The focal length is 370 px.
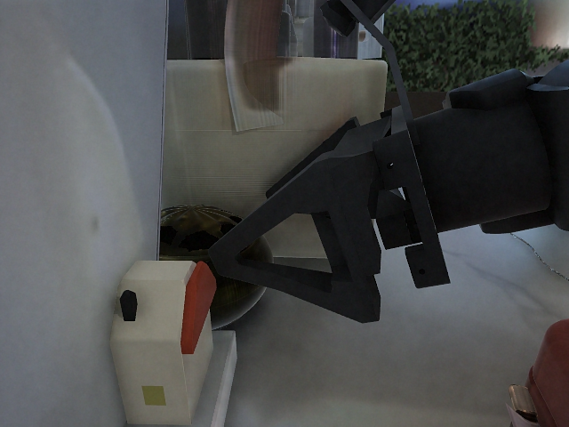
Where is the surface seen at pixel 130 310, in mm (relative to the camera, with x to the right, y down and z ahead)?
(-53, 34, 126)

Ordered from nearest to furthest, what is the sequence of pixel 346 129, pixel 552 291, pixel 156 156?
pixel 156 156 < pixel 346 129 < pixel 552 291

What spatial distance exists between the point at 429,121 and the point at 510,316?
0.489 feet

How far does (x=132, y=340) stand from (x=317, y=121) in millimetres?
178

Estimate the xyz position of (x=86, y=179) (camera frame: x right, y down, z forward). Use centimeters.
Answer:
(-6.1, -1.1, 11.4)

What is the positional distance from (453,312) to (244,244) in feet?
0.506

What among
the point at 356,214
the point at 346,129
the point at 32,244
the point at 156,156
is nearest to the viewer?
the point at 32,244

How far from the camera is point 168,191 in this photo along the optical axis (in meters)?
0.277

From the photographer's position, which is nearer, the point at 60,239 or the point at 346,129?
the point at 60,239

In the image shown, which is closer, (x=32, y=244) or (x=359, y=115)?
(x=32, y=244)

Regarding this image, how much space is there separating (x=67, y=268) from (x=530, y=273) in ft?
1.007

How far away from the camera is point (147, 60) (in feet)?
0.525

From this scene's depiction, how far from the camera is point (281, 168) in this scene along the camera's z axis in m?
0.261

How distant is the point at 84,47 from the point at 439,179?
5.41 inches

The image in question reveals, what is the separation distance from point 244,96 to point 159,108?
81 millimetres

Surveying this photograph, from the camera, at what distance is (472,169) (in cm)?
14.8

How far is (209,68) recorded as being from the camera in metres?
0.240

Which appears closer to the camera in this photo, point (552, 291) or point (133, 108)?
point (133, 108)

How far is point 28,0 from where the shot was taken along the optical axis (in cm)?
8.9

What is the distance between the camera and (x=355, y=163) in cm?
12.3

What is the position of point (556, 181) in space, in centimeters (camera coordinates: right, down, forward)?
(10.4, -1.2, 13.9)

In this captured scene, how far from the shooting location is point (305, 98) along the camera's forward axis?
0.243 metres

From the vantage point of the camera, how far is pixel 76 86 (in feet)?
0.355
